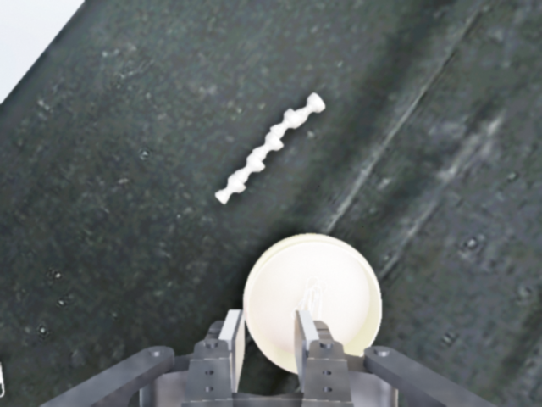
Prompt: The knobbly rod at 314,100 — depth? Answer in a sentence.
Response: Relative to the camera, the knobbly rod at 314,100 sits at a depth of 224 millimeters.

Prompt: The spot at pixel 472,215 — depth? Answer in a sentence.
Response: From the look of it, the spot at pixel 472,215 is 237 millimeters from the camera.

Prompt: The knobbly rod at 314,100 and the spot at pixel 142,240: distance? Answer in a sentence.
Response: A string stretched from the knobbly rod at 314,100 to the spot at pixel 142,240 would measure 126 millimeters.

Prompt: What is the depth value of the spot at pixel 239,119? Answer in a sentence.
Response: Along the camera's viewing axis, the spot at pixel 239,119 is 234 millimeters out.

